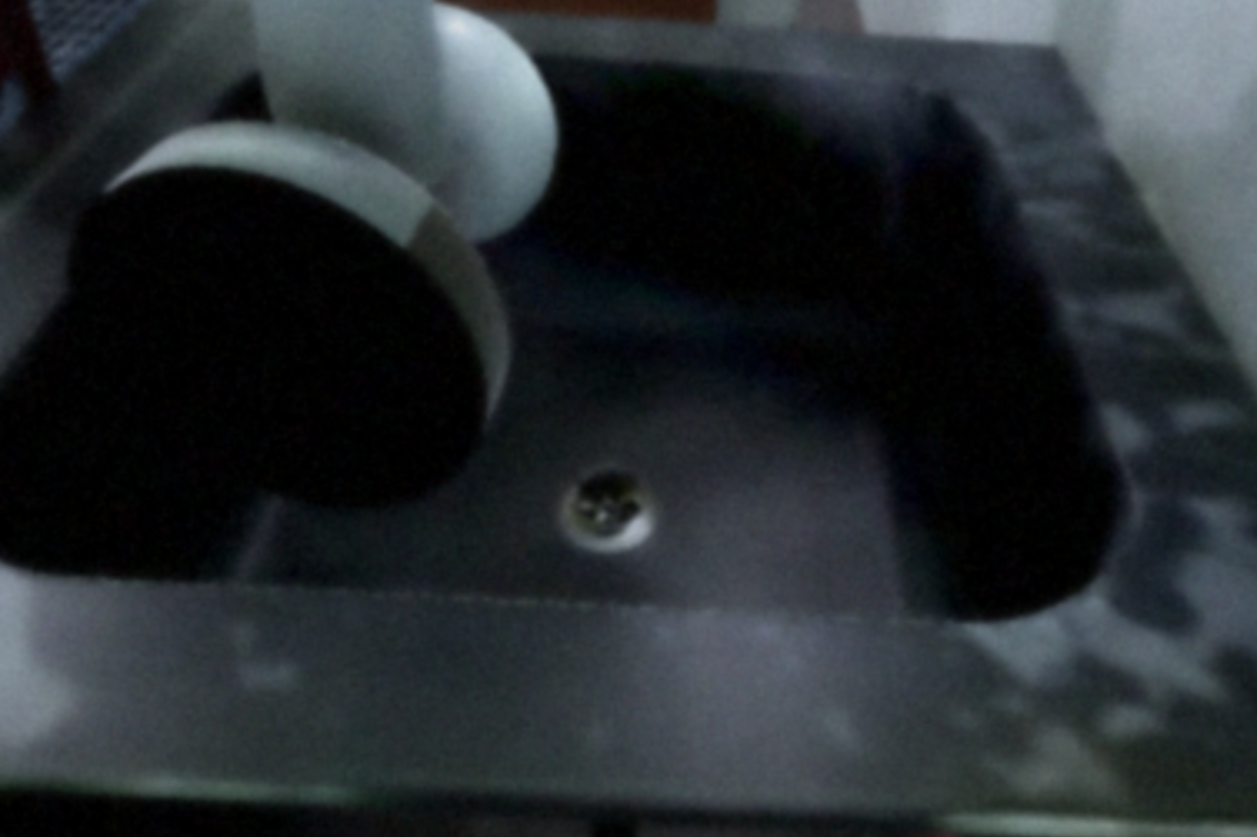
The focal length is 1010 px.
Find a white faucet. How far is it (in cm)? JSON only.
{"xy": [245, 305], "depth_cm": 16.0}
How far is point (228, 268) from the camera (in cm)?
15.6
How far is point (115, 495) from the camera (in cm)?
48.8
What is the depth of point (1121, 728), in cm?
31.1
